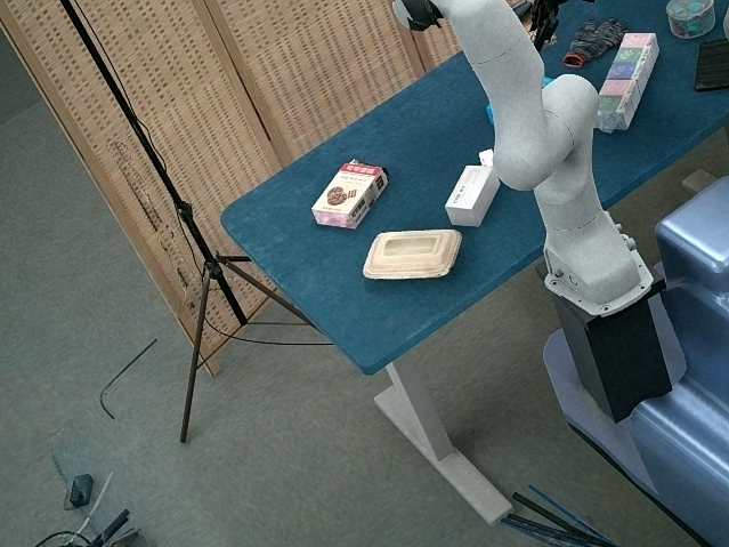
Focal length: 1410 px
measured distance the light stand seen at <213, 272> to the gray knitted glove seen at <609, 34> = 122 cm.
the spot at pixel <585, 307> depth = 264 cm.
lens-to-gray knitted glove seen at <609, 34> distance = 325 cm.
